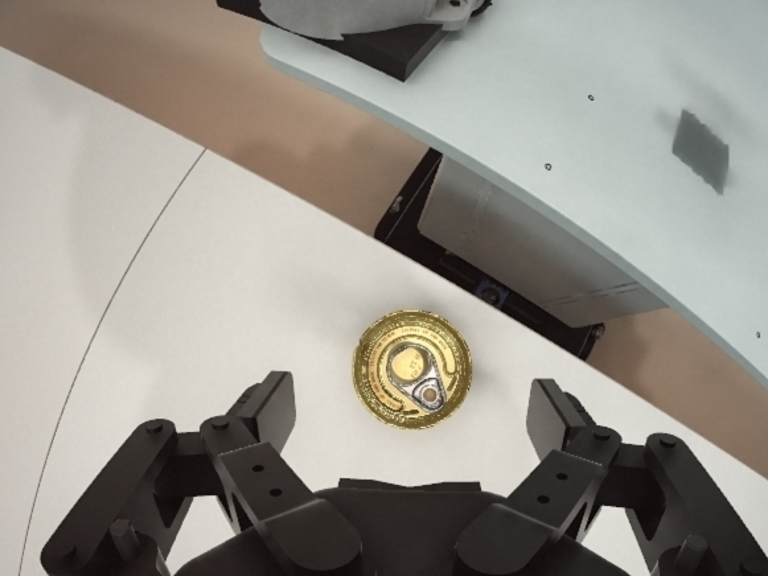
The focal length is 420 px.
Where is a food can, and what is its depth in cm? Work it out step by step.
Location: (407, 393)
Opposite edges: (411, 309), (411, 430)
Size in the image = 430 − 309 = 121 px
Actual size ≈ 5.3 cm
Distance = focal length × actual size / size in the image = 420 × 5.3 / 121 = 18.4 cm
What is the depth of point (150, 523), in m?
0.07
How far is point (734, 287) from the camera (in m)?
0.27
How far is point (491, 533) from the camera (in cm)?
6.0
